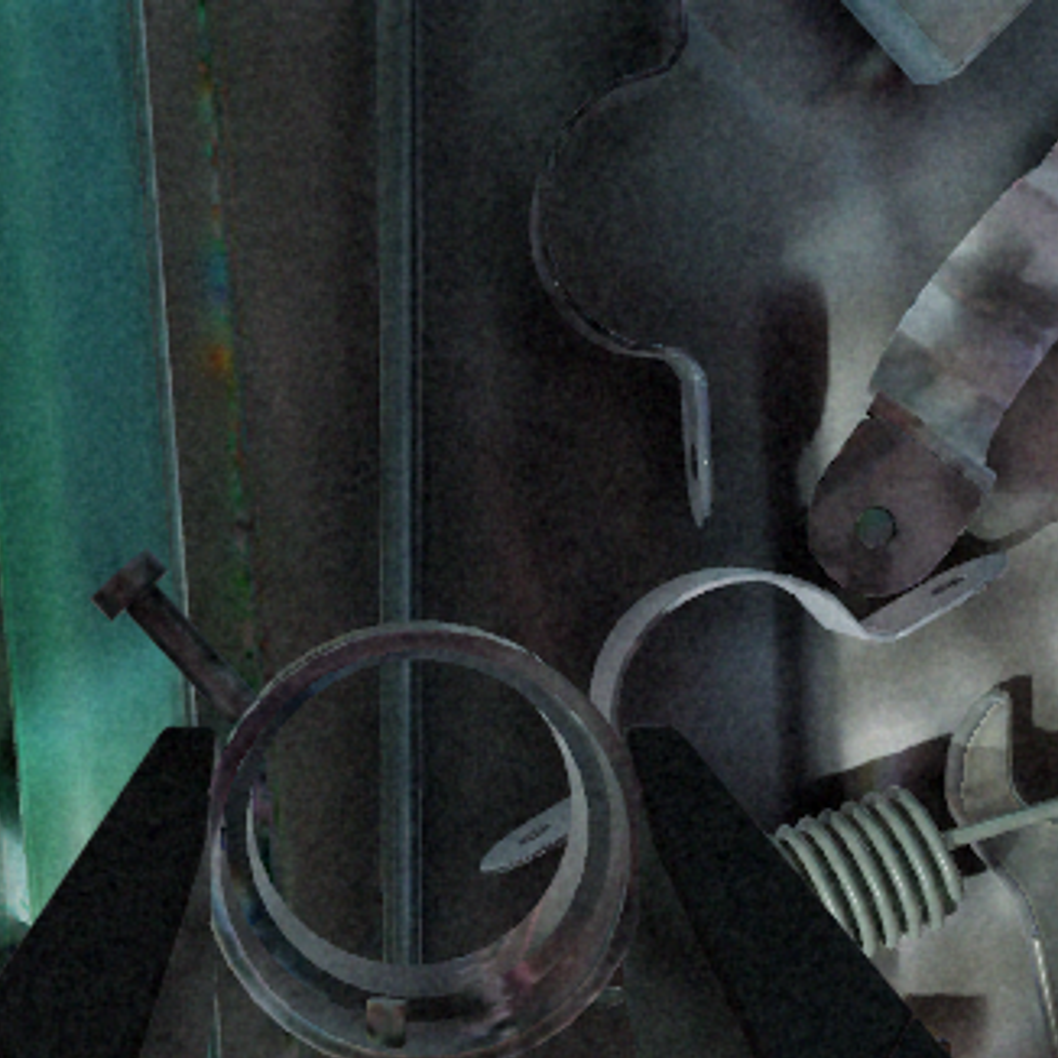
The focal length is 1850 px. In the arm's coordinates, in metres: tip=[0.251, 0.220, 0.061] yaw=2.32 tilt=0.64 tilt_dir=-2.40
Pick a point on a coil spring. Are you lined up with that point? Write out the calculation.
Coil spring: at (900, 861)
Going straight down, the gripper lands at: (362, 658)
Gap right in the picture ≈ 0.067 m
Gap up in the picture ≈ -0.024 m
Picture right, in the arm's axes = (cos(yaw), sin(yaw)) = (cos(2.32), sin(2.32)) = (-0.681, 0.732)
Picture up, in the arm's axes = (-sin(yaw), cos(yaw)) = (-0.732, -0.681)
Move = gap right × picture right + gap up × picture up = 0.067 × (-0.681, 0.732) + (-0.024) × (-0.732, -0.681) = (-0.028, 0.065) m
New position = tip + move = (0.251, 0.220) + (-0.028, 0.065) = (0.223, 0.285) m
Distance to move = √((-0.028)² + 0.065²) = 0.071 m
Lined up (within 0.02 m)? 0.071 ≥ 0.02, so no
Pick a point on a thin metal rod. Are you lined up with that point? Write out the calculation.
Thin metal rod: at (400, 111)
Going straight down, the gripper lands at: (362, 658)
Gap right in the picture ≈ 0.005 m
Gap up in the picture ≈ 0.070 m
Picture right, in the arm's axes = (cos(yaw), sin(yaw)) = (cos(2.32), sin(2.32)) = (-0.681, 0.732)
Picture up, in the arm's axes = (-sin(yaw), cos(yaw)) = (-0.732, -0.681)
Move = gap right × picture right + gap up × picture up = 0.005 × (-0.681, 0.732) + 0.070 × (-0.732, -0.681) = (-0.055, -0.044) m
New position = tip + move = (0.251, 0.220) + (-0.055, -0.044) = (0.196, 0.176) m
Distance to move = √((-0.055)² + (-0.044)²) = 0.070 m
Lined up (within 0.02 m)? 0.070 ≥ 0.02, so no
